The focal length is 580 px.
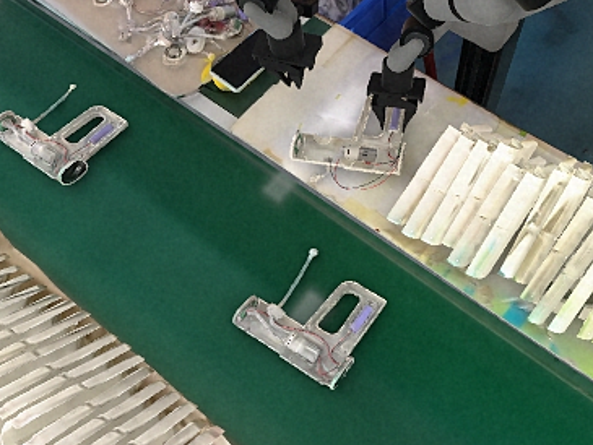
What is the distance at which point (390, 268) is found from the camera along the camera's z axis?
103.9 centimetres

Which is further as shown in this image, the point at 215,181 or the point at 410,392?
the point at 215,181

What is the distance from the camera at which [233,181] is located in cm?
115.8

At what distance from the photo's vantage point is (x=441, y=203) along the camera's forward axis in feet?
3.15

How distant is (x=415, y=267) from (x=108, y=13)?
2.924 ft

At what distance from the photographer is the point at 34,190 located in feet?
3.96

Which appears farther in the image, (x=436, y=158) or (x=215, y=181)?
(x=215, y=181)

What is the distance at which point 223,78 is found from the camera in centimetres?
118.3

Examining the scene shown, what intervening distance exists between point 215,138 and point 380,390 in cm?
60.0

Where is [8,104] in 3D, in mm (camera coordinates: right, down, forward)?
(-602, -251, 1305)

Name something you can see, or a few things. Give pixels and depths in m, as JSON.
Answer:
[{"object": "white assembly", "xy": [72, 164], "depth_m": 1.165}]

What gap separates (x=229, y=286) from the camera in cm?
106.8

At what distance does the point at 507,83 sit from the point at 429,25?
1.28 metres

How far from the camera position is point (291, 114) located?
1170 mm

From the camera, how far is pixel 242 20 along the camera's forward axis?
4.170ft

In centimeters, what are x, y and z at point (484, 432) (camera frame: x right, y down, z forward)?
(30.6, 34.1, 90.5)

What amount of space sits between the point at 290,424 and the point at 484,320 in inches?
14.75
